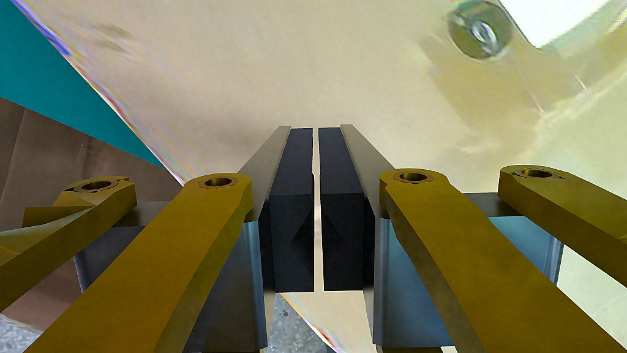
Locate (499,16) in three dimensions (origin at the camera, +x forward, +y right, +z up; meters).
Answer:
(0.184, 0.090, 0.077)

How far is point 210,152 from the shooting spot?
0.183 metres

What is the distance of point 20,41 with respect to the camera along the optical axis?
466 mm

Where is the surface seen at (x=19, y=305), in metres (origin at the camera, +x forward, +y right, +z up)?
(0.731, -0.563, -0.246)

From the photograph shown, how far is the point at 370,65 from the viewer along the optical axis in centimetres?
17.7

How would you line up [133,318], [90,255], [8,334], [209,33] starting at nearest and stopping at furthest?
[133,318] < [90,255] < [209,33] < [8,334]

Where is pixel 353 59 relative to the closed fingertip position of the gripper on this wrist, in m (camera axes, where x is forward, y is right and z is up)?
(0.044, 0.018, 0.047)

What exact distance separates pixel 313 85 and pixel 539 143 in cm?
11.3

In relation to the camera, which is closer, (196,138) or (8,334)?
(196,138)

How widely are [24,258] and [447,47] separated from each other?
7.25 inches

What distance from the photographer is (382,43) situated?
0.583 ft

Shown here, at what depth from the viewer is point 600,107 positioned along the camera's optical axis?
0.191 metres

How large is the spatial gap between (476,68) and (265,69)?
0.100 m

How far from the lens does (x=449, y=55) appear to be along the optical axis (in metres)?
0.181

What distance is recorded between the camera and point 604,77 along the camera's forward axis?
0.625ft

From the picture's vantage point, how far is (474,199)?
2.38 inches

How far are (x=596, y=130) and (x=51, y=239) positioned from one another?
0.228 m

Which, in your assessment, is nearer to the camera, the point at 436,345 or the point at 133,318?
the point at 133,318

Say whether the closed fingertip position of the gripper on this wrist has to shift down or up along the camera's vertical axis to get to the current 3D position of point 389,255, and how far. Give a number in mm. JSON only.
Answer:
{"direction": "down", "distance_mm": 18}

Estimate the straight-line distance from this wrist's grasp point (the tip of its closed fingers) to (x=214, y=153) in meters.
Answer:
0.070

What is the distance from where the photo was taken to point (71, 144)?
1099 millimetres

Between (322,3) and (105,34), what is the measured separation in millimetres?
103

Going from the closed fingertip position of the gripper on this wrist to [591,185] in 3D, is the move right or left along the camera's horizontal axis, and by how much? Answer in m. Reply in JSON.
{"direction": "right", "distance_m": 0.036}

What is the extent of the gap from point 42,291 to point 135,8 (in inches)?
32.67

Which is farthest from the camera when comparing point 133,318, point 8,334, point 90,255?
point 8,334

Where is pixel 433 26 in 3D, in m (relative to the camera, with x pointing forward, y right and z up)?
(0.181, 0.057, 0.071)

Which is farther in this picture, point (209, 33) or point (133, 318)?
point (209, 33)
